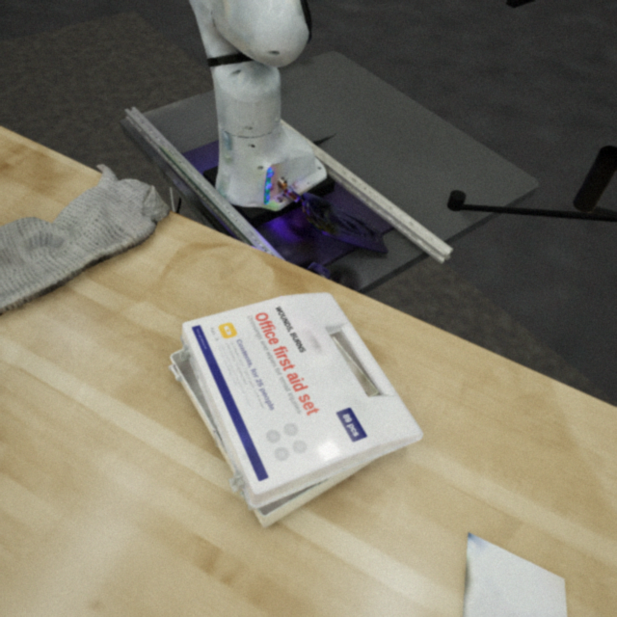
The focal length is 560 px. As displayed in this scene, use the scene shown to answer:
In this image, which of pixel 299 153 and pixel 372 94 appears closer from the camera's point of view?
pixel 299 153

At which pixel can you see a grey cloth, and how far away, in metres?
(59, 254), 0.792 metres

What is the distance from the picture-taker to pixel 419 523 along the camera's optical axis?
59.4 cm

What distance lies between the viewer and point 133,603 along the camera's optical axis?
20.90 inches

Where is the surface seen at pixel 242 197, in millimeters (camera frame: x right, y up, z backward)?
(-123, 207, -1031)

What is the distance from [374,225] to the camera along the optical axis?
1.087 m

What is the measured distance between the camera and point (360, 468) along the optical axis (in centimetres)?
62.0

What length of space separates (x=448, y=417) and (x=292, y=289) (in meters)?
0.277

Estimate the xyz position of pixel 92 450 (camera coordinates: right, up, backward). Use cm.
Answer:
(-24.3, -16.0, -62.5)

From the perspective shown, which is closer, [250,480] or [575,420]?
[250,480]

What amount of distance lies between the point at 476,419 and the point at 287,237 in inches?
20.56

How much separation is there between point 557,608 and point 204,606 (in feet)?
1.130

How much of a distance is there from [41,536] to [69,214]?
1.570ft

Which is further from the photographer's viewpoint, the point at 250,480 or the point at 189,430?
the point at 189,430

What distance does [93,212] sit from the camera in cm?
83.4

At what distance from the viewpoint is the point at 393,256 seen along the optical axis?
105.0 cm

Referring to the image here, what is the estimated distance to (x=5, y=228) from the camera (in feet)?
2.541

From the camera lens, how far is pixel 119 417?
653mm
